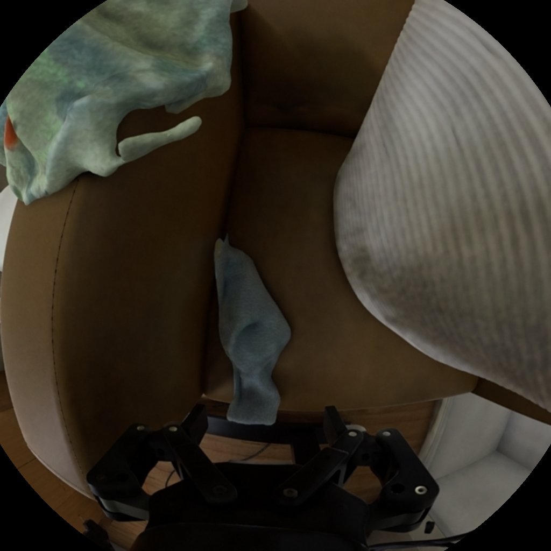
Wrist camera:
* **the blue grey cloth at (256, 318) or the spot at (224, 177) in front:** The blue grey cloth at (256, 318)
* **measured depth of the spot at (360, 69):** 21.2cm
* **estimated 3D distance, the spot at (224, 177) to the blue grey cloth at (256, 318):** 21.6cm
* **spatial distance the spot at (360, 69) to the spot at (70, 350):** 43.3cm
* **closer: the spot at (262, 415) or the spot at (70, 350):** The spot at (70, 350)
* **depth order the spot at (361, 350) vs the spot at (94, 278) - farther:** The spot at (361, 350)
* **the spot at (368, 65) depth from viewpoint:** 20.1cm
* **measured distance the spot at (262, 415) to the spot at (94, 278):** 23.6cm
